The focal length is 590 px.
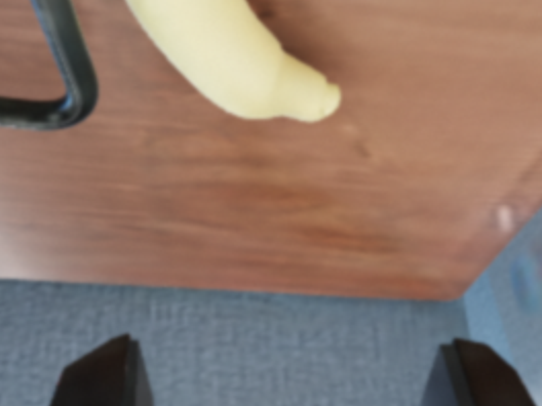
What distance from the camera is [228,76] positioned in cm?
16.1

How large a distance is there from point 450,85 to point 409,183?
62 millimetres

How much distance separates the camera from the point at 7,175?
0.259 metres

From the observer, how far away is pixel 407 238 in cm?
30.1

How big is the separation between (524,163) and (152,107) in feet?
0.494

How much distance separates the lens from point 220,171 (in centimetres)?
25.3

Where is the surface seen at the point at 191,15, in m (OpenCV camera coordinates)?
(-0.019, -0.046, 0.142)

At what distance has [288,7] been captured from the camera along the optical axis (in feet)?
0.582

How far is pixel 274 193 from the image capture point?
0.876 feet

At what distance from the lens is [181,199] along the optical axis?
0.273 metres

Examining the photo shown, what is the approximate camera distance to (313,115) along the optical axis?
18.4 centimetres

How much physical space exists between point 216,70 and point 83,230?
17.1 centimetres

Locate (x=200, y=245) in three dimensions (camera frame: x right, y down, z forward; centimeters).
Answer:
(-3.7, 2.1, 31.1)

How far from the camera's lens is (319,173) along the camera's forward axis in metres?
0.252

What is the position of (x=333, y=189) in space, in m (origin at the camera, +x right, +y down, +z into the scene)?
(0.028, -0.007, 0.263)
